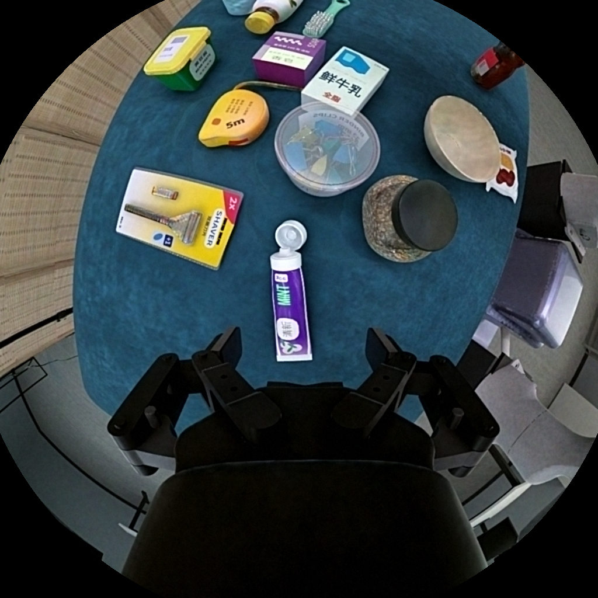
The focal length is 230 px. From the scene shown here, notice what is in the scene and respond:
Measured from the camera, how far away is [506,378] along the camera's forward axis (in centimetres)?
27.9

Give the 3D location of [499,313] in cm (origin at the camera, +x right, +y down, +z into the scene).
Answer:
(49.0, 3.6, 39.8)

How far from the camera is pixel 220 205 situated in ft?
0.791

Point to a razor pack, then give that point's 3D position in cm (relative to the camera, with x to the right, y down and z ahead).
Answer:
[164,205], at (-17.4, -12.1, 23.9)

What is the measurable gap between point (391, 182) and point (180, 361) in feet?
0.725

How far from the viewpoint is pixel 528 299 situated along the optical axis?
298 millimetres

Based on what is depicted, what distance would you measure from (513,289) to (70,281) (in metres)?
1.353

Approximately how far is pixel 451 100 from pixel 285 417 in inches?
13.97

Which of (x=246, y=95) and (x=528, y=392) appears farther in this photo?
(x=528, y=392)

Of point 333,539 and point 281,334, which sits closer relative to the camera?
point 333,539

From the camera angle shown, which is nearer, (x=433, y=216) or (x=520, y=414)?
(x=433, y=216)

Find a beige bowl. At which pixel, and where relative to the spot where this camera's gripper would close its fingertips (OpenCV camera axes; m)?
(457, 139), offset (0.218, -0.250, 0.050)

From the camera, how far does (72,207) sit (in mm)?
458

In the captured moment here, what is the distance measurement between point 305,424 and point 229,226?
0.238 metres

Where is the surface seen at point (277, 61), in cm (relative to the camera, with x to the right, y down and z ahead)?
(-2.4, -27.1, 15.4)

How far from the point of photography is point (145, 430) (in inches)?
2.28

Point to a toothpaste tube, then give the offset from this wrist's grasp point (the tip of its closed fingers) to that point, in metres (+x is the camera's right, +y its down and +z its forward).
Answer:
(294, 295), offset (-0.008, -0.030, 0.088)

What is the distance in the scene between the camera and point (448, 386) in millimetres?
74

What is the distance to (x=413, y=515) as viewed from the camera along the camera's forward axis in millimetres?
17

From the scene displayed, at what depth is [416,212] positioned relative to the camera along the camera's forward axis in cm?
15.7
